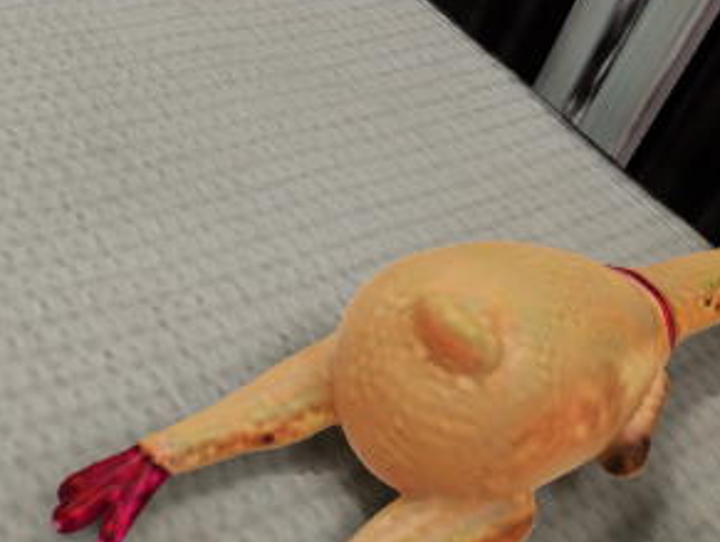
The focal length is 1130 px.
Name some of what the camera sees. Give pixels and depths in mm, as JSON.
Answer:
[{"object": "rubber chicken", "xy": [458, 434], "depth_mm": 284}]

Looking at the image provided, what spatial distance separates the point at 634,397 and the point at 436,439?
0.068 metres

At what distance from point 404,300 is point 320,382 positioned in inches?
1.47

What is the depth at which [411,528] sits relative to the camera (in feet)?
0.948

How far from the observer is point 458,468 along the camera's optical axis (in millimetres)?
288

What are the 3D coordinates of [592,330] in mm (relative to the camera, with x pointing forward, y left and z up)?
(307, -60, -15)

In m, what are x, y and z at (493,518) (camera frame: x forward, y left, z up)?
(0.296, -0.033, -0.062)

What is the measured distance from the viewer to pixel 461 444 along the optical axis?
28.5 centimetres

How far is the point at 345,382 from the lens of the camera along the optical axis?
0.987 feet

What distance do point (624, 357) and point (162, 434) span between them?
0.124m

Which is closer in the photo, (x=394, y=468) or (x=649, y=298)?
(x=394, y=468)

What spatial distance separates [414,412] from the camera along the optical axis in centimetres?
28.6

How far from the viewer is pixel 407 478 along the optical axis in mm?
296

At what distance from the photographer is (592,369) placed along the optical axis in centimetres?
30.1

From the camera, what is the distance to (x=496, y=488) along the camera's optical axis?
0.294 metres

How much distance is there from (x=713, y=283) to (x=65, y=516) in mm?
220
